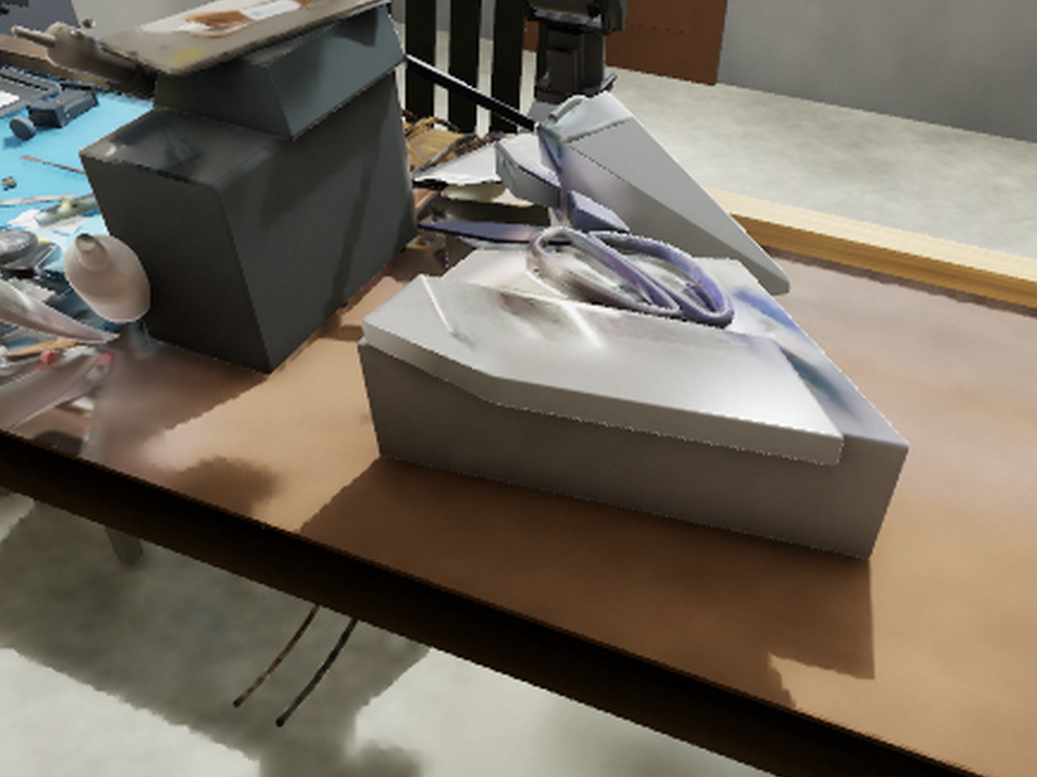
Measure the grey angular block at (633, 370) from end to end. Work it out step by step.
Real size ≈ 21.9 cm
Edges: (362, 321), (819, 404)
Size in the image = √((819 - 362)² + (404 - 321)²) = 464 px
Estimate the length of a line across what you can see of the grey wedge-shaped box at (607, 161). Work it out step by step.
Real size ≈ 8.4 cm
Edges: (551, 218), (643, 126)
Size in the image = √((643 - 551)² + (218 - 126)²) = 130 px
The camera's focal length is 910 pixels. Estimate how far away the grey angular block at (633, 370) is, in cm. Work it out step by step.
Distance from the camera = focal length × real size / size in the image = 910 × 21.9 / 464 = 43.0 cm
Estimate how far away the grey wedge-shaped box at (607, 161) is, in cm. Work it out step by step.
Distance from the camera = focal length × real size / size in the image = 910 × 8.4 / 130 = 58.8 cm
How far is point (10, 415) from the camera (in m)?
0.508
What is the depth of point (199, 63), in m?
0.499
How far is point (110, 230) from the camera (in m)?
0.544
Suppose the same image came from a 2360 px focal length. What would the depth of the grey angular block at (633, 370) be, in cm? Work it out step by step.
Distance from the camera = focal length × real size / size in the image = 2360 × 21.9 / 464 = 111.4 cm
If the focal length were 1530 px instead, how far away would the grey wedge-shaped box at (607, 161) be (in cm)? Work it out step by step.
Distance from the camera = focal length × real size / size in the image = 1530 × 8.4 / 130 = 98.9 cm
